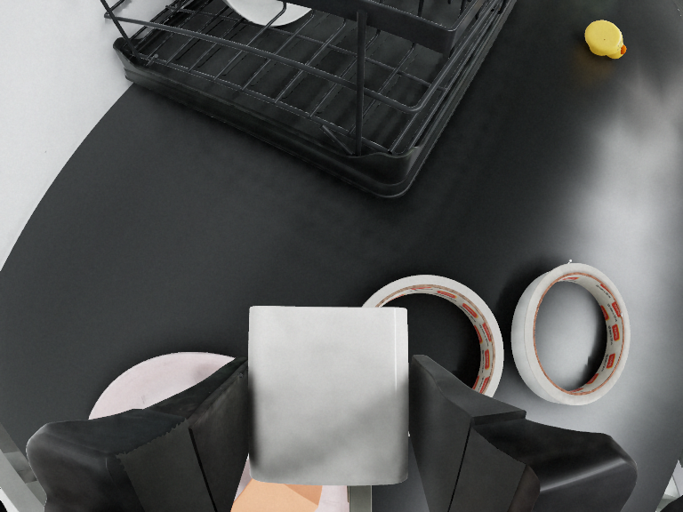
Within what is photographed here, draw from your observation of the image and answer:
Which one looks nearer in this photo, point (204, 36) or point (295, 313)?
point (295, 313)

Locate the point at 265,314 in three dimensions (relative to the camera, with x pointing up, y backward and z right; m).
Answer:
(-0.016, -0.093, -0.021)

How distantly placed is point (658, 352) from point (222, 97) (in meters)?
0.400

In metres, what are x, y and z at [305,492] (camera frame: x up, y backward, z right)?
(-0.118, -0.148, -0.018)

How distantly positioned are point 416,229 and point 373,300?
2.36 inches

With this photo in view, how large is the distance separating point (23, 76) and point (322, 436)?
1.083ft

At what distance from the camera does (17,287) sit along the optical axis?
0.211 m

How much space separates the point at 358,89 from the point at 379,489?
0.720ft

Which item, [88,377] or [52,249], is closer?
[88,377]

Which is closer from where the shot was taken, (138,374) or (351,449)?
(351,449)

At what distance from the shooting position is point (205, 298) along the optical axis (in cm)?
21.0

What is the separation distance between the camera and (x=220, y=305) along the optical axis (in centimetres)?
20.9

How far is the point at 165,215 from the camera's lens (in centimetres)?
22.7

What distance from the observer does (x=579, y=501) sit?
32mm

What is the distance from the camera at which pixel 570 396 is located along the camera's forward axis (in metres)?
0.172

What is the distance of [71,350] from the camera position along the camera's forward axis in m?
0.198

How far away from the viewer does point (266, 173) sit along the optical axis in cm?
23.5
